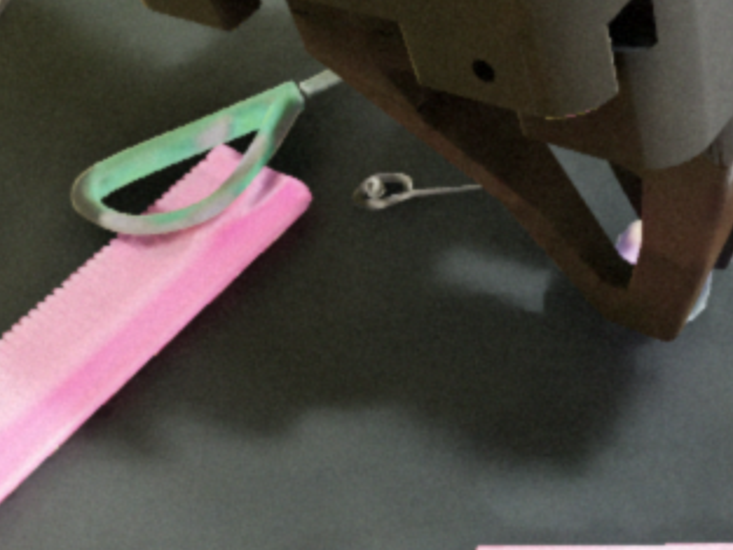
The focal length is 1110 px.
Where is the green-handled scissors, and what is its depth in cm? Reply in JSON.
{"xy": [87, 188], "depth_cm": 23.0}
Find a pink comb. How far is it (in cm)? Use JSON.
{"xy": [160, 303], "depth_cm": 21.6}
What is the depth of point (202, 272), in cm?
21.9
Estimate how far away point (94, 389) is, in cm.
20.6
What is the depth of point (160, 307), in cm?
21.5
